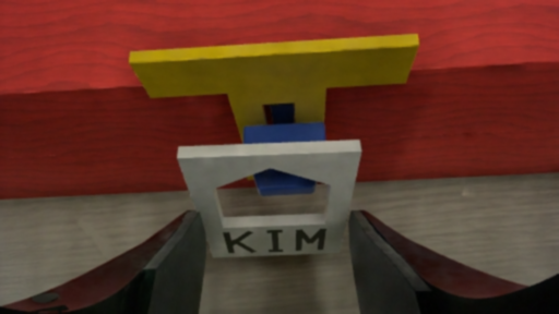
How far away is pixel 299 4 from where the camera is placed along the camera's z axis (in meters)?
0.141

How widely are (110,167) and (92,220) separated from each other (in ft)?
0.127

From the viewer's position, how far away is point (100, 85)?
5.20 inches

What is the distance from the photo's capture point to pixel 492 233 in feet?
0.631

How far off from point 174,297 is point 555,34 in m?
0.128

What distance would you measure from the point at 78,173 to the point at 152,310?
0.386ft

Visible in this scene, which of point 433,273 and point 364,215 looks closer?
point 433,273

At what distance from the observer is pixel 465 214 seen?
197 mm

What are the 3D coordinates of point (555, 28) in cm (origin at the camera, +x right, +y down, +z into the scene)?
(8.1, -3.8, 13.1)

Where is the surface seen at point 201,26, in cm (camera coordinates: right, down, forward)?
(-2.4, -4.1, 13.9)

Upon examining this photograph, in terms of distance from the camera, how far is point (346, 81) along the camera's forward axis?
0.121m

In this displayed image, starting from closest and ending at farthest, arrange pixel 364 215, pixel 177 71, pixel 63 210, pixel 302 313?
pixel 177 71 → pixel 364 215 → pixel 302 313 → pixel 63 210

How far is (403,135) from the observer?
16.4 centimetres

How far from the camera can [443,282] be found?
0.079 meters

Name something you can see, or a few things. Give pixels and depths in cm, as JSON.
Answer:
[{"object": "red case", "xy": [347, 61], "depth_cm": 11.3}, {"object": "kim tag", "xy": [270, 236], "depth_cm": 15.4}]

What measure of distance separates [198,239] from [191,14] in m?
0.071

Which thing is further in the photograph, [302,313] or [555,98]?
[302,313]

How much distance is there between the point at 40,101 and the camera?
137 mm
